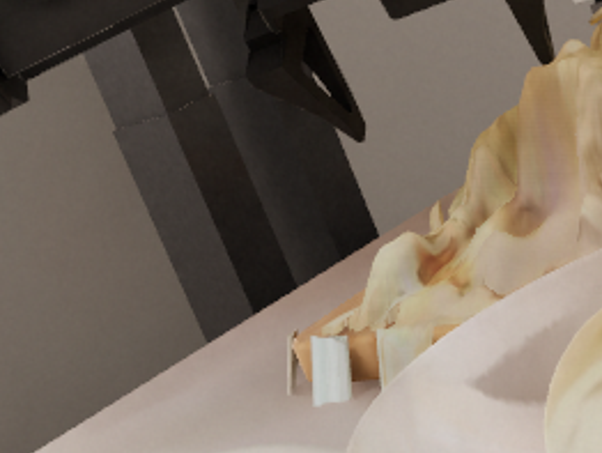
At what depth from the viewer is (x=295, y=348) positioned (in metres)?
0.537

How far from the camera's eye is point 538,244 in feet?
1.610

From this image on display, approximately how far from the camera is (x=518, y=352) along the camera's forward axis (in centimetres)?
32.2

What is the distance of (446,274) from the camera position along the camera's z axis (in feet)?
1.692

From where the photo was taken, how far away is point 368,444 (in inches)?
10.96

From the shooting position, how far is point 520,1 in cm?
59.3

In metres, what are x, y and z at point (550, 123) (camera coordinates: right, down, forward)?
(0.096, -0.040, 0.519)

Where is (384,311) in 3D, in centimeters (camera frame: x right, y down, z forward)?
(3.2, 3.2, 51.8)

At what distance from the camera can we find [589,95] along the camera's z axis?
0.497 meters

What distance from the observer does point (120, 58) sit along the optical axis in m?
1.004

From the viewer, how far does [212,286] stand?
1039mm
